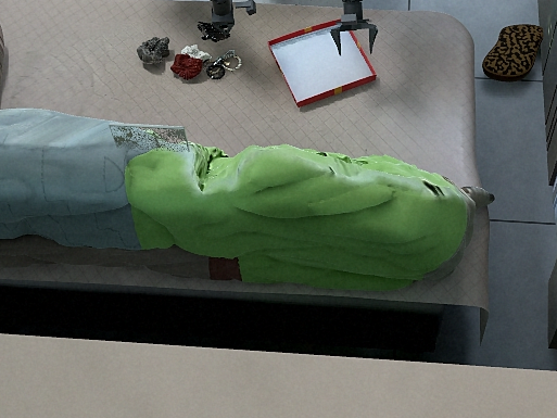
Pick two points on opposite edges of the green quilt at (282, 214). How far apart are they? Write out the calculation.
Actual span ≈ 83.6 cm
Opposite edges: (129, 202), (465, 229)
Apparent span = sqrt((465 - 129)^2 + (229 - 202)^2) = 337 px
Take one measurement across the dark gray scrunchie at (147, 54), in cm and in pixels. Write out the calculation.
Actual span ≈ 9.8 cm
Opposite edges: (137, 51), (168, 49)
Apparent span = sqrt((168 - 137)^2 + (51 - 49)^2) = 31 px
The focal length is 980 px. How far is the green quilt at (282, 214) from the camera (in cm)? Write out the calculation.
Distance = focal length * actual span / apparent span = 980 * 83.6 / 337 = 243.1 cm
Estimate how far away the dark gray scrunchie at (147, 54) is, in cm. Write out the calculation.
Distance = focal length * actual span / apparent span = 980 * 9.8 / 31 = 309.8 cm
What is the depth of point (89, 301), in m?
2.79
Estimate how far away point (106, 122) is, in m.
2.41
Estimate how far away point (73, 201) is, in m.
2.36
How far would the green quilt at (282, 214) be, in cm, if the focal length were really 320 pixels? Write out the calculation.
Distance = focal length * actual span / apparent span = 320 * 83.6 / 337 = 79.4 cm
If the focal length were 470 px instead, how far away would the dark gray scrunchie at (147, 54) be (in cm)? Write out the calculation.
Distance = focal length * actual span / apparent span = 470 * 9.8 / 31 = 148.6 cm
